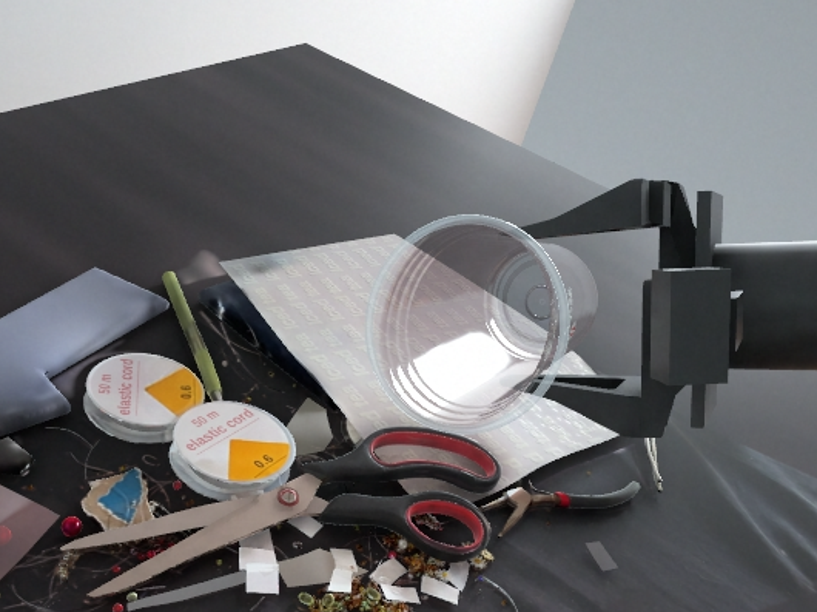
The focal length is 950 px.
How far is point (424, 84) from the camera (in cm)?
192.8
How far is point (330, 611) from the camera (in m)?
0.443
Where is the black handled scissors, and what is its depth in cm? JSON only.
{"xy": [247, 518], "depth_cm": 46.3}
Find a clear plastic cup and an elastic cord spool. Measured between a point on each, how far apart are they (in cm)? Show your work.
Clear plastic cup: pixel (429, 346), depth: about 44.7 cm
Elastic cord spool: pixel (224, 432), depth: about 50.0 cm
Offset in the image plane: about 11.4 cm
Depth offset = 50.0 - 44.7 = 5.3 cm
Total distance = sqrt(offset in the image plane^2 + depth offset^2) = sqrt(11.4^2 + 5.3^2) = 12.6 cm
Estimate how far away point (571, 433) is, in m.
0.600
